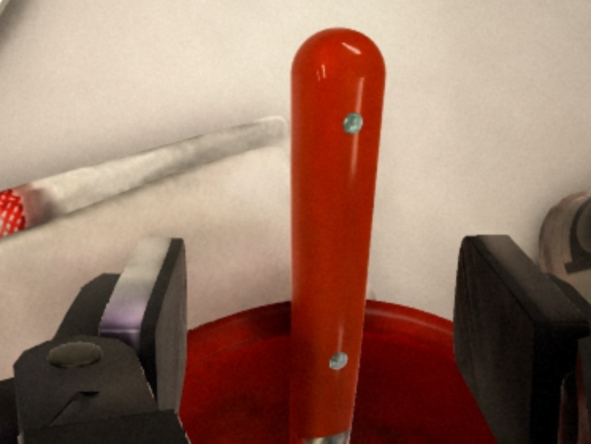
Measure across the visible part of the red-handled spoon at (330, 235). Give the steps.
Physical span ≈ 1.6 cm
Edges: (290, 235), (370, 235)
Span in pixels = 370 - 290 = 80 px
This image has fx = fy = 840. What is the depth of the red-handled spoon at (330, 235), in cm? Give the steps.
Distance from the camera = focal length · physical span / span in pixels = 840 · 1.6 / 80 = 16.8 cm
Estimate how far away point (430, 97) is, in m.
0.286
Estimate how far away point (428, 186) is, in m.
0.278
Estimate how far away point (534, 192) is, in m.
0.291
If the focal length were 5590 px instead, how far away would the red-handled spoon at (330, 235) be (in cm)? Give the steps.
Distance from the camera = focal length · physical span / span in pixels = 5590 · 1.6 / 80 = 111.8 cm
